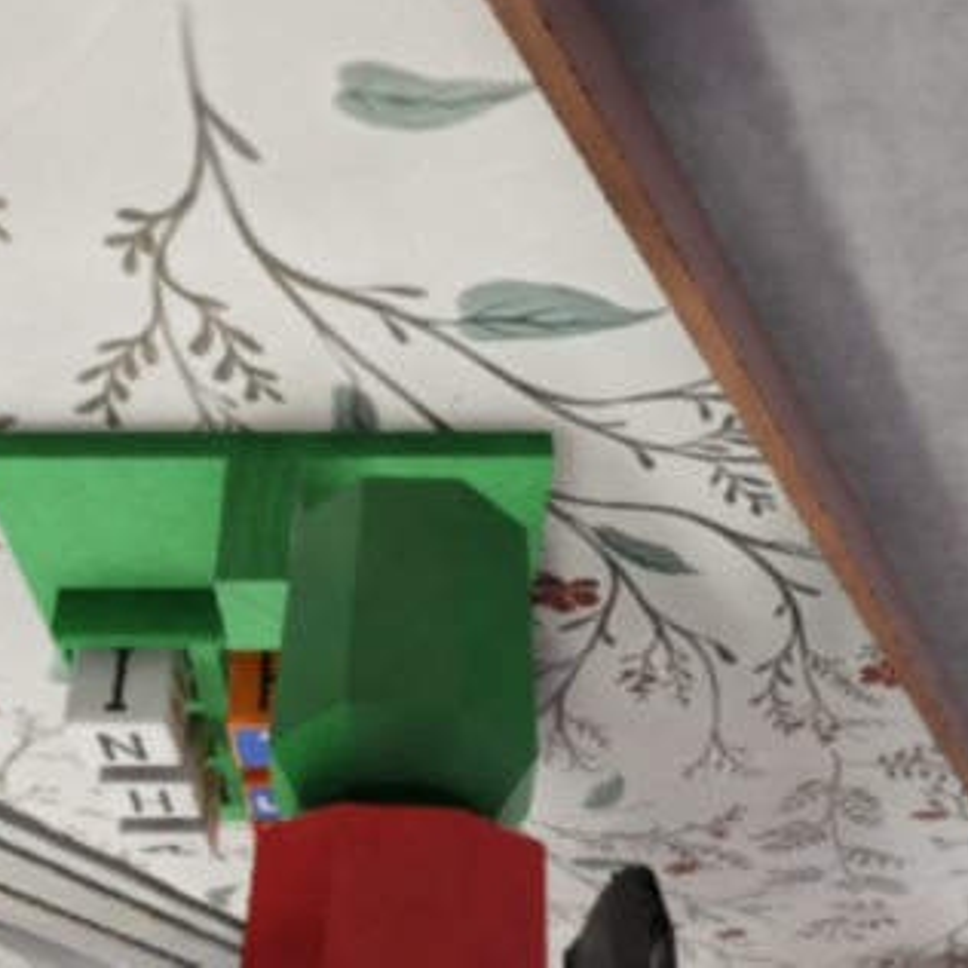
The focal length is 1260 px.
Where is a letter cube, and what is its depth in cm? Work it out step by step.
Location: (117, 727)
Edge pixels: (65, 706), (186, 706)
Apparent size = 186 - 65 = 121 px
Actual size ≈ 2.4 cm
Distance from the camera = focal length * actual size / apparent size = 1260 * 2.4 / 121 = 25.0 cm
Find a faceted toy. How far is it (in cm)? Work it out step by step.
Location: (408, 571)
Edge pixels: (282, 643), (532, 656)
Apparent size = sqrt((532 - 282)^2 + (656 - 643)^2) = 250 px
Actual size ≈ 2.2 cm
Distance from the camera = focal length * actual size / apparent size = 1260 * 2.2 / 250 = 11.1 cm
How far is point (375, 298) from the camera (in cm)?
19.4
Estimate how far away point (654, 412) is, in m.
0.217
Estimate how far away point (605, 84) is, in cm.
13.5
